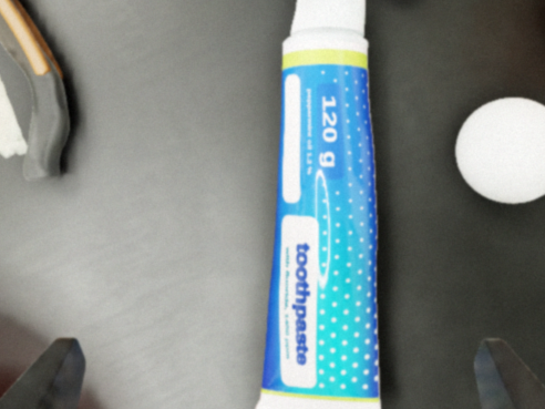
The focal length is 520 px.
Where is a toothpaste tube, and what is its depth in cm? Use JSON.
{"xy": [320, 256], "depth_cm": 18.8}
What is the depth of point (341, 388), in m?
0.195
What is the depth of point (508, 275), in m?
0.215
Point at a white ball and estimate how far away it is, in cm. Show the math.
Pixel: (513, 133)
Opposite edges: (512, 97), (512, 202)
Apparent size = 202 - 97 = 105 px
True size ≈ 3.8 cm
Depth = focal length × true size / apparent size = 520 × 3.8 / 105 = 18.8 cm
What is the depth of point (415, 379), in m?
0.214
